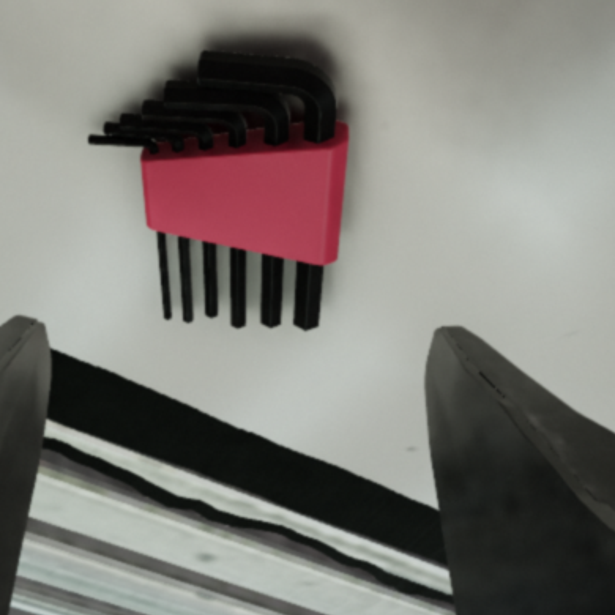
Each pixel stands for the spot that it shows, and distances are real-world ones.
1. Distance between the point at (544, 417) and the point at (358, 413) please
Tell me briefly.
Approximately 0.117 m.
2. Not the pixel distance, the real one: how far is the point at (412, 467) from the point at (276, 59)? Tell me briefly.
About 0.122 m.
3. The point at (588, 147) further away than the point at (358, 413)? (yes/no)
No.
